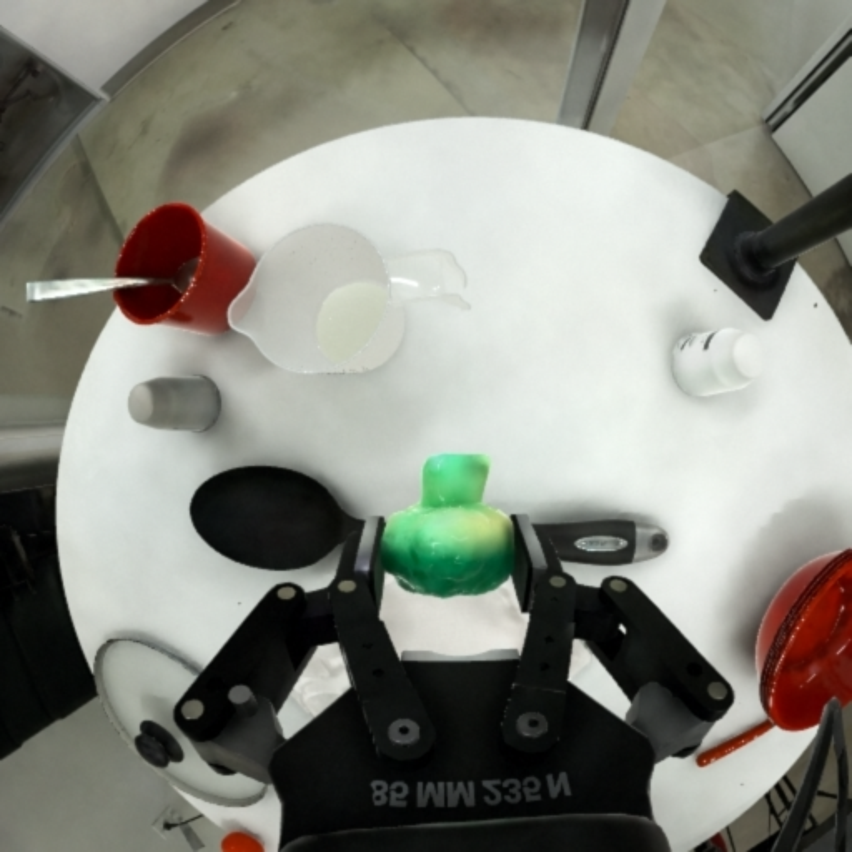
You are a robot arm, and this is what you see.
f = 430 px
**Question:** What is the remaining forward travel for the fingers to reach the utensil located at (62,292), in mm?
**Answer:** 72 millimetres.

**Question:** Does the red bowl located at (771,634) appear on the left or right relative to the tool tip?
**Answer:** Right.

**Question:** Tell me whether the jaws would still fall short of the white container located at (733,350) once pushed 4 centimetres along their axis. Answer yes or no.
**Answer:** Yes.

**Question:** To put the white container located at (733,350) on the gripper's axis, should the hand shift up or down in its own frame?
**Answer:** Up.

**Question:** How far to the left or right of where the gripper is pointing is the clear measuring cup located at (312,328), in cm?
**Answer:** 9 centimetres left.

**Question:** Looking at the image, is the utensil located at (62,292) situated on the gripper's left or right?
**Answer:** Left.

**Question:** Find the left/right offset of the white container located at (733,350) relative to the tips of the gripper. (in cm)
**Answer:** 17 centimetres right.

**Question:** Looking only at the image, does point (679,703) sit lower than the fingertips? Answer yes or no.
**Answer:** Yes.

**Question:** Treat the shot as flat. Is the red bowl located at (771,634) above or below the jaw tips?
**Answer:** Below.

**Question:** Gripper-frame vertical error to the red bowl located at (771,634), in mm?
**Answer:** 123 millimetres down.

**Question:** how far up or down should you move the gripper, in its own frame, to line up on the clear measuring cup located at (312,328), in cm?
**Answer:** 6 centimetres up.

